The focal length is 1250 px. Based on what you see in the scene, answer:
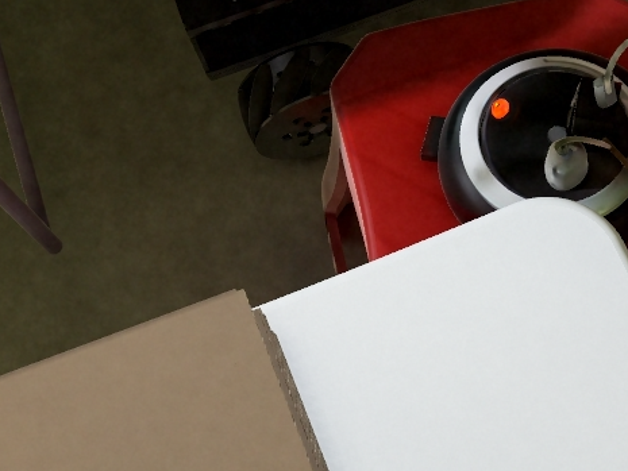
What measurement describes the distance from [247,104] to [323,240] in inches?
7.49

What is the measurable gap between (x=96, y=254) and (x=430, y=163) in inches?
25.22

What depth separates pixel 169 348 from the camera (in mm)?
582

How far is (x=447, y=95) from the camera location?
1.06m

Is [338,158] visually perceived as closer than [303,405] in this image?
No

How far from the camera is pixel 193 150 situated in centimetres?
158.8

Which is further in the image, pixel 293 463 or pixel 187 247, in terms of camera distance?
pixel 187 247

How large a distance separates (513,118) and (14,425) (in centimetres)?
52.7

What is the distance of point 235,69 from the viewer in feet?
4.81

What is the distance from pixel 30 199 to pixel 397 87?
0.63 metres

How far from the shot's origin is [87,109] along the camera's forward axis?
1626mm

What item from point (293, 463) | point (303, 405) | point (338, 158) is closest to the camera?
point (293, 463)

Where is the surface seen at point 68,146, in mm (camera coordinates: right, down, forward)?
(-313, -114, 1612)

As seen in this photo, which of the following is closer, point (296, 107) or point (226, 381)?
point (226, 381)

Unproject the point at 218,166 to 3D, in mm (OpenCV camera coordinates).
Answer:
(-120, -86, 1576)

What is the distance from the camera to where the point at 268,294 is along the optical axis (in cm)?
151.1

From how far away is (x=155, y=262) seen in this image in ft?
5.07

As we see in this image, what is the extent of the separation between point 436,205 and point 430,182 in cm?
2.1

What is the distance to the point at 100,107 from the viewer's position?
162.5cm

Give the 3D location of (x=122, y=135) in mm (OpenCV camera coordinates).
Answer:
(-244, -127, 1607)

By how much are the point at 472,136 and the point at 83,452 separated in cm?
49.5

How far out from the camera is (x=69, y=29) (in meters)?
1.67

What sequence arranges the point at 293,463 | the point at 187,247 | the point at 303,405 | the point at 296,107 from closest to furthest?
the point at 293,463, the point at 303,405, the point at 296,107, the point at 187,247
